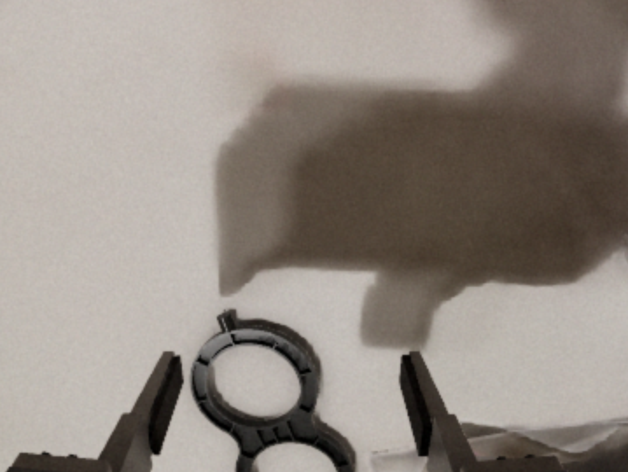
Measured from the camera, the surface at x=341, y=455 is 264 mm away.
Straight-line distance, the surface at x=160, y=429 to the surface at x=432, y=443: 86 mm.
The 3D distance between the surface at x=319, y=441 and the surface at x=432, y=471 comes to 114 mm.
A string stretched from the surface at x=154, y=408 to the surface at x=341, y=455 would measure 127 mm.
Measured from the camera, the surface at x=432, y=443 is 160 mm away.
